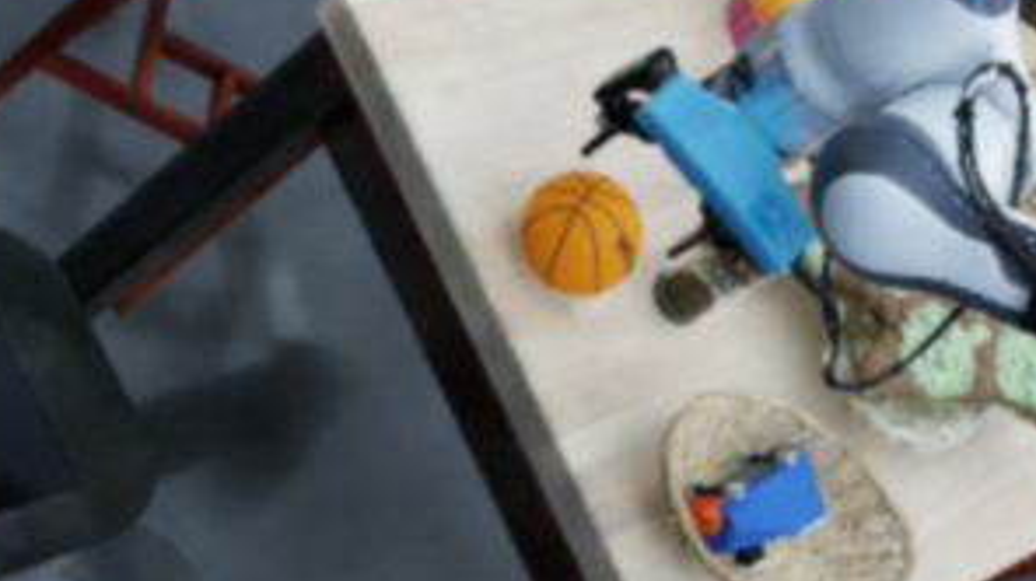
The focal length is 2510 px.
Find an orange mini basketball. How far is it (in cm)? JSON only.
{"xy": [565, 243], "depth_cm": 175.2}
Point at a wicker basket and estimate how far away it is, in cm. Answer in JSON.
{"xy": [785, 561], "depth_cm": 187.8}
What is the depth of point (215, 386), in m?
2.84
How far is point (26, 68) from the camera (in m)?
2.59
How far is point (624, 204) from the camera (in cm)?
176.6
